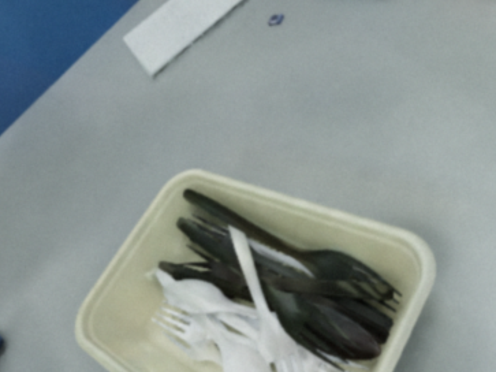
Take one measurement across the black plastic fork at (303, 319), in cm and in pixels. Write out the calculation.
Real size ≈ 2.5 cm
Endpoints: (290, 336), (315, 306)
Size in pixels = √((315 - 290)² + (336 - 306)²) = 39 px
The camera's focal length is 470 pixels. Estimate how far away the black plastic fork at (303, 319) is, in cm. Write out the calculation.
Distance from the camera = focal length · real size / size in pixels = 470 · 2.5 / 39 = 30.1 cm
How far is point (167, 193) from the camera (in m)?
0.366
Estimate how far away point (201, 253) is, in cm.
36.8
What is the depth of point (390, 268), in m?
0.279
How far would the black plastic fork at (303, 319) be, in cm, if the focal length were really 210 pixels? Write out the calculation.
Distance from the camera = focal length · real size / size in pixels = 210 · 2.5 / 39 = 13.5 cm
